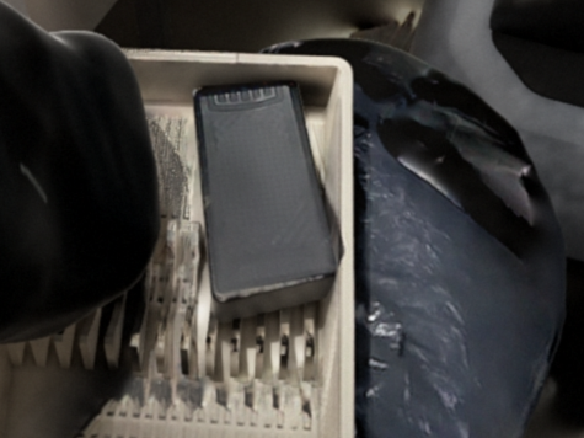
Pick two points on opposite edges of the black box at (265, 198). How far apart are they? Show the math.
Real size ≈ 12.6 cm
Edges: (201, 204), (320, 193)
Size in pixels = sqrt((320 - 201)^2 + (204 - 193)^2) = 120 px
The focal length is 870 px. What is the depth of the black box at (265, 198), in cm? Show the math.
Depth = focal length * real size / size in pixels = 870 * 12.6 / 120 = 91.3 cm
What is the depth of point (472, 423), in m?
0.89
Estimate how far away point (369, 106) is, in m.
1.06
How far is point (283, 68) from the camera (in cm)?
98.2
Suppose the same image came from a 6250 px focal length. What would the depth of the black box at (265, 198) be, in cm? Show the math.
Depth = focal length * real size / size in pixels = 6250 * 12.6 / 120 = 656.2 cm
